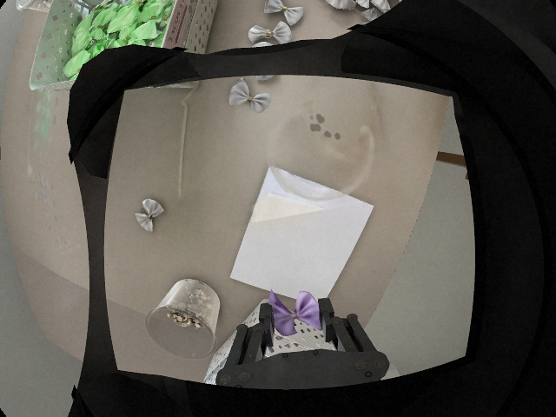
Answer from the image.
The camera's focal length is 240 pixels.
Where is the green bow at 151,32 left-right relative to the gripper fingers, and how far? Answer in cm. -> 13.5 centimetres left
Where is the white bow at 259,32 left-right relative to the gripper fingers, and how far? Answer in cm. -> 3.3 centimetres left
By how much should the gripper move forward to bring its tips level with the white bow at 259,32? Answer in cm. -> 11.4 centimetres
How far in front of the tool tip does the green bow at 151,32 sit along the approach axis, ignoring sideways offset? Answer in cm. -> 6.3 centimetres
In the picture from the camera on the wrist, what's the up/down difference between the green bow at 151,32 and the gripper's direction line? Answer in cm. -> 23.7 centimetres up
